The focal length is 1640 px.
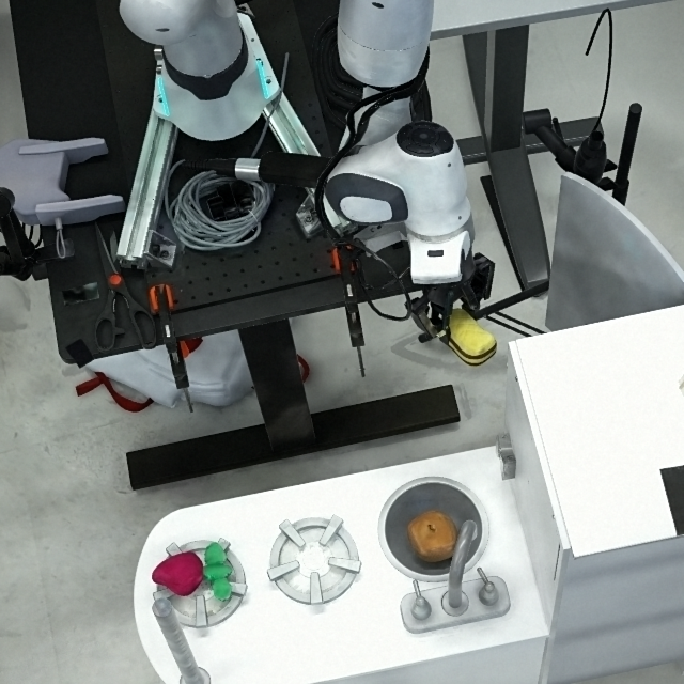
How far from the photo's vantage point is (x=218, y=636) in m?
2.390

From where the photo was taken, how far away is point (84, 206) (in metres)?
2.374

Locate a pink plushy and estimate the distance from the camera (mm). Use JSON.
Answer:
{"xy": [184, 569], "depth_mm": 2370}

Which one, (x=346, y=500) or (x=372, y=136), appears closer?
(x=372, y=136)

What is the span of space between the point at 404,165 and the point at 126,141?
589 millimetres

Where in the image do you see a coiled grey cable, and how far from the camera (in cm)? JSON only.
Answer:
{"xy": [183, 210], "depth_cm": 237.0}

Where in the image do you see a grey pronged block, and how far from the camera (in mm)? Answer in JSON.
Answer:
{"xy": [35, 171], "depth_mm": 2411}

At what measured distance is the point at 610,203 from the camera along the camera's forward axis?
2.168 m

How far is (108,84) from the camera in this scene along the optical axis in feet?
8.258

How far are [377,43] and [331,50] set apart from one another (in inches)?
24.70

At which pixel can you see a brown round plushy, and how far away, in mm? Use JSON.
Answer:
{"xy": [424, 538], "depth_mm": 2440}

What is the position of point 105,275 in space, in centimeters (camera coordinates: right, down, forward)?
(-34.2, -9.6, 237.2)

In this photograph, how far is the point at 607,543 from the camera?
6.620ft

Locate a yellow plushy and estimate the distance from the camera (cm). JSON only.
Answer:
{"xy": [465, 332], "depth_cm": 225.3}

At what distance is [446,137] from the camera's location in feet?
6.703

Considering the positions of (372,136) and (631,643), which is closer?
(372,136)

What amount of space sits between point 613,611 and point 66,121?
1.092 m

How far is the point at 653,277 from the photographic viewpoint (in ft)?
7.237

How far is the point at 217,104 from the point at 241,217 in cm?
16.9

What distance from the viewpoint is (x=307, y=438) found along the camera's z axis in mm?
2931

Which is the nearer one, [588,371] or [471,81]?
[588,371]

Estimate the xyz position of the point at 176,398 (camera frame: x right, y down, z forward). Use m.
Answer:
(-0.306, 0.104, 3.044)
